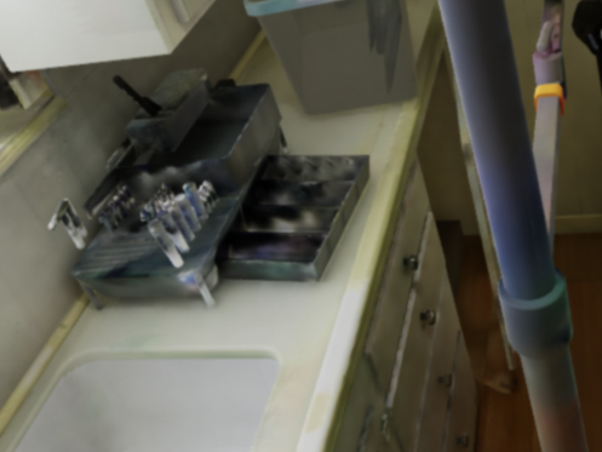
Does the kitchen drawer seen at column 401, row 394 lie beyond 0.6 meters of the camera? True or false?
true
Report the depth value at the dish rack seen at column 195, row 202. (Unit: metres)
1.08 meters, roughly.
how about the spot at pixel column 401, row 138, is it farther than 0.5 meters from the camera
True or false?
true
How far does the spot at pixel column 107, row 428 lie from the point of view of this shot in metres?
The camera is 1.20 meters from the spot at pixel column 107, row 428.
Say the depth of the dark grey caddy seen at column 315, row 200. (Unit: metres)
1.21 meters.
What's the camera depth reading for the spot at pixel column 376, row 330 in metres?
Estimated at 1.13 meters.
